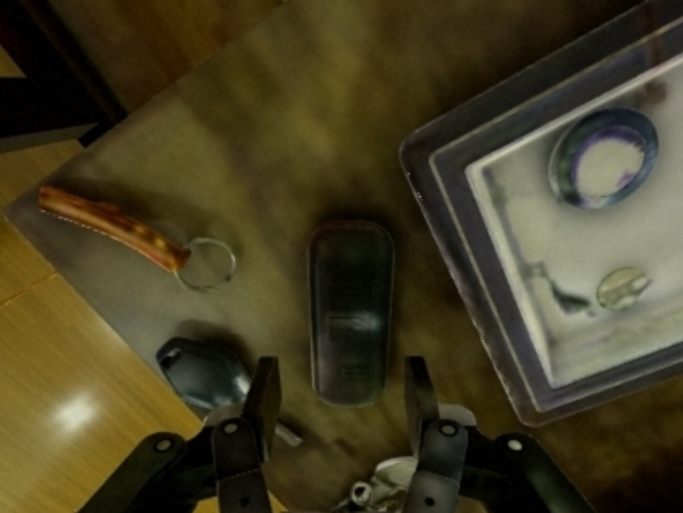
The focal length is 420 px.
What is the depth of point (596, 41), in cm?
12.4
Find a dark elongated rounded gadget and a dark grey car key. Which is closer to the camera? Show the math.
Dark elongated rounded gadget: pixel (361, 290), depth ~ 17.6 cm
Dark grey car key: pixel (214, 377), depth ~ 20.0 cm
Comparison: 17.6 < 20.0
Closer: dark elongated rounded gadget
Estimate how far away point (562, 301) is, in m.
0.188
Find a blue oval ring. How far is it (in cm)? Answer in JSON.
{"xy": [610, 162], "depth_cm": 15.1}
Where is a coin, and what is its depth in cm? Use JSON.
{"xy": [627, 290], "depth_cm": 18.3}
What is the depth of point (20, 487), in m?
1.377
